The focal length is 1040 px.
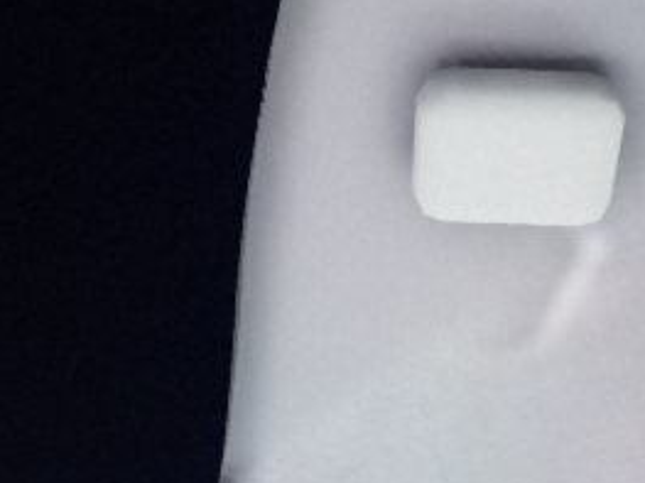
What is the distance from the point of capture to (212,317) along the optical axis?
7.69 inches

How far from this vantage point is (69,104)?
17.0cm

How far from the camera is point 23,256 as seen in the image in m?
0.19

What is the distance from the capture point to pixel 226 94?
6.57 inches

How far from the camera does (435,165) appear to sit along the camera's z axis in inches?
6.64

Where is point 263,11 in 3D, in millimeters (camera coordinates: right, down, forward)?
(-9, -35, 158)

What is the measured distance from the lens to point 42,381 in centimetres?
20.8

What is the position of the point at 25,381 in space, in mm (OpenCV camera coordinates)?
(-58, 27, 209)

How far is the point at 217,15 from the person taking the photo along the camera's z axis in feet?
0.52

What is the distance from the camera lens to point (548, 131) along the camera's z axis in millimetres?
163

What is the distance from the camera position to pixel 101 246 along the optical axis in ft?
0.61
